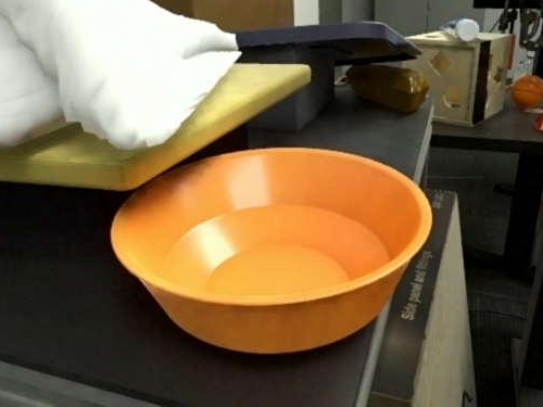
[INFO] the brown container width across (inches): 2.0
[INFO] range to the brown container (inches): 23.5
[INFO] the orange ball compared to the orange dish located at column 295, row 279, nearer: orange dish
